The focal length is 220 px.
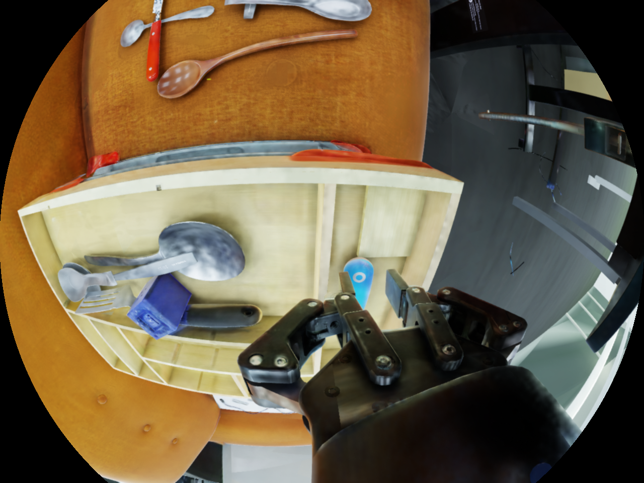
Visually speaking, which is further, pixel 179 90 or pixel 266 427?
pixel 266 427

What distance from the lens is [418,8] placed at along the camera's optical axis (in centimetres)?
16.6

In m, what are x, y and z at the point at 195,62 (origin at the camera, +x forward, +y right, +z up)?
(0.160, -0.139, 0.197)

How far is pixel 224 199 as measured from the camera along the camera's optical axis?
0.475 feet

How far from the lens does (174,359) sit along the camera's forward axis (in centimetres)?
20.2

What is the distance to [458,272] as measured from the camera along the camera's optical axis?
42.72 inches

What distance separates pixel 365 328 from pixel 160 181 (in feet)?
0.427

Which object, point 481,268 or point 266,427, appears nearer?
point 266,427

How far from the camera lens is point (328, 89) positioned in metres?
0.208

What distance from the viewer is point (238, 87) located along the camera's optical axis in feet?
0.637

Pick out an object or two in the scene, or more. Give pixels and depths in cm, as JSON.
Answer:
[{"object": "silver utensil", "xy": [187, 260], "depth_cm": 15.3}, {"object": "red handled knife", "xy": [150, 75], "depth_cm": 14.8}, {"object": "silver spoon", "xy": [216, 262], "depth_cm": 16.5}, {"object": "brown spoon", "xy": [176, 83], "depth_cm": 17.2}]

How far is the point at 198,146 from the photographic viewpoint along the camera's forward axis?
0.223 m

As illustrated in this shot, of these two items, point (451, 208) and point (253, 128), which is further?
point (253, 128)

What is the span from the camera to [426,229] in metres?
0.154

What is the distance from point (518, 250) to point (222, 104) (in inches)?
69.94

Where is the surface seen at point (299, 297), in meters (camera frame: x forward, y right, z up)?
(0.197, -0.020, -0.051)

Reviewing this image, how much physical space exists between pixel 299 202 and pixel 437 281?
1160 mm

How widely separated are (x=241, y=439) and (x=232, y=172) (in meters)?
1.033
